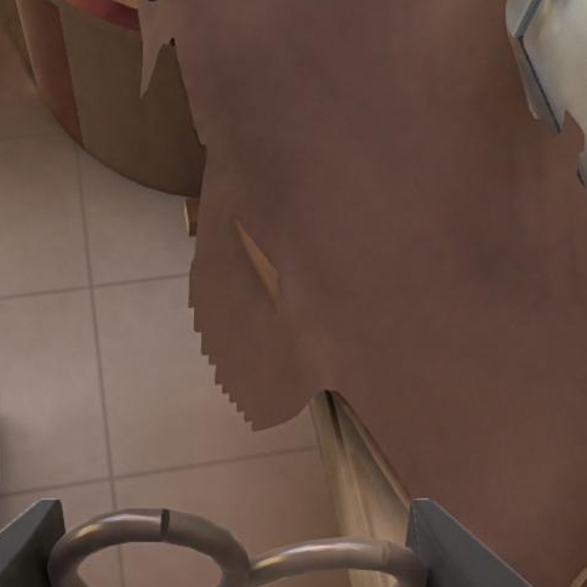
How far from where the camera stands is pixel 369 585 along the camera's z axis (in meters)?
0.271

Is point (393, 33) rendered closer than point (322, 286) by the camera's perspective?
No

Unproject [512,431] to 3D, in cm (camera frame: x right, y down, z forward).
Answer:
(7.4, 4.7, 27.2)

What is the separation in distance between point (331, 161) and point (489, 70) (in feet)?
0.234

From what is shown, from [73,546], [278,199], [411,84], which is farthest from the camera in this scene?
[411,84]

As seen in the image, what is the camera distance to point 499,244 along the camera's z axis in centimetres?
31.2

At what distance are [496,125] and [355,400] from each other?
134 mm

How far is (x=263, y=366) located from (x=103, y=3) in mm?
790

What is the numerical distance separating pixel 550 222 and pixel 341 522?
14.0 centimetres

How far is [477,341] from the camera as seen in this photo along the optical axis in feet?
0.940

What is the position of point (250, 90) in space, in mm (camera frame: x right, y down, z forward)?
(-19, -86, 339)

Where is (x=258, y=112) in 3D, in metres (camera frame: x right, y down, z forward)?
(-0.015, -0.076, 0.335)

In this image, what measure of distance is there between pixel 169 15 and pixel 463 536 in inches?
12.39

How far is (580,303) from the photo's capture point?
300 mm

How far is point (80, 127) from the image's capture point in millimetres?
1252

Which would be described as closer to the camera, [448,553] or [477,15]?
[448,553]

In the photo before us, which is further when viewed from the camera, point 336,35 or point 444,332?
point 336,35

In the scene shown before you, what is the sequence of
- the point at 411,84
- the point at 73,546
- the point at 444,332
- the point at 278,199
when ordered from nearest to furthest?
the point at 73,546 < the point at 444,332 < the point at 278,199 < the point at 411,84

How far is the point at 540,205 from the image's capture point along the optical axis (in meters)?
0.318

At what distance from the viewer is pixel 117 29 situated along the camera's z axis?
0.954 meters

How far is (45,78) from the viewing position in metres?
1.248

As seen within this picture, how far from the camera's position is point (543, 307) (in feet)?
0.985

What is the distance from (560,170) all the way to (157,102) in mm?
863
